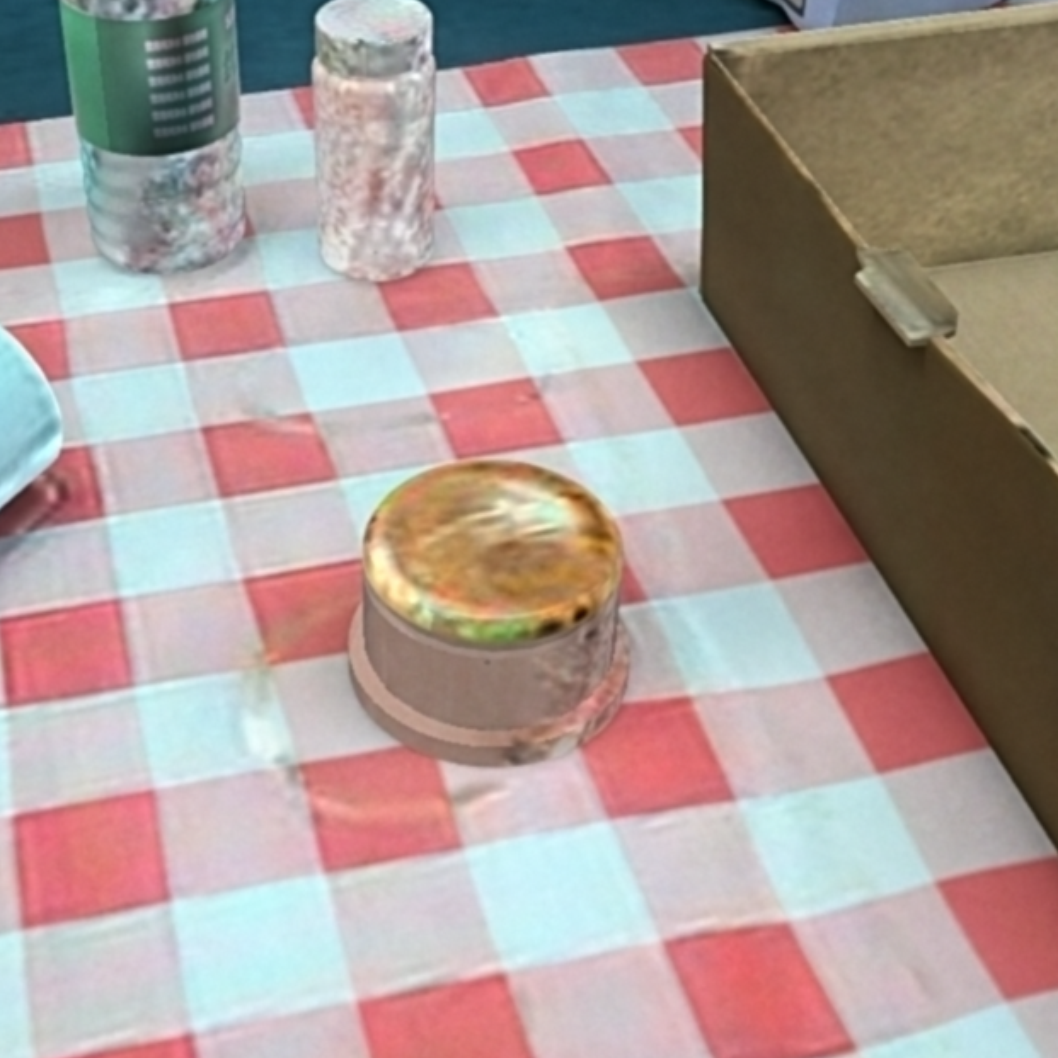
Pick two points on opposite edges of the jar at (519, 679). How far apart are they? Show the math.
Physical size ≈ 8.1 cm
Edge pixels: (349, 670), (626, 685)
Size in the image = sqrt((626 - 349)^2 + (685 - 670)^2) = 277 px
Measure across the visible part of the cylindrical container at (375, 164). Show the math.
Physical size ≈ 4.6 cm
Edge pixels: (315, 169), (434, 167)
Size in the image = sqrt((434 - 315)^2 + (169 - 167)^2) = 119 px
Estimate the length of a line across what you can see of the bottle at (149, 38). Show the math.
Physical size ≈ 6.4 cm
Edge pixels: (64, 46), (236, 30)
Size in the image = sqrt((236 - 64)^2 + (46 - 30)^2) = 173 px
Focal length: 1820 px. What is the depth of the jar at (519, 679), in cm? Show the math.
Depth = focal length * physical size / size in the image = 1820 * 8.1 / 277 = 53.2 cm
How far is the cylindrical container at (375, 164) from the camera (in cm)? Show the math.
Depth = focal length * physical size / size in the image = 1820 * 4.6 / 119 = 70.4 cm
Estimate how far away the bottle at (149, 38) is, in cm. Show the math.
Depth = focal length * physical size / size in the image = 1820 * 6.4 / 173 = 67.3 cm
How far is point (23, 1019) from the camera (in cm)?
46.1
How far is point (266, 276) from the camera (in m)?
0.725
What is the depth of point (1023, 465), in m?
0.469
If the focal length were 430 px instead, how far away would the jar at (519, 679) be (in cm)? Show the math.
Depth = focal length * physical size / size in the image = 430 * 8.1 / 277 = 12.6 cm
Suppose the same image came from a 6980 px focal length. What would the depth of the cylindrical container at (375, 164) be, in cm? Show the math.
Depth = focal length * physical size / size in the image = 6980 * 4.6 / 119 = 269.8 cm
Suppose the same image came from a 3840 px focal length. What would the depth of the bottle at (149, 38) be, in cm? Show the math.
Depth = focal length * physical size / size in the image = 3840 * 6.4 / 173 = 142.1 cm
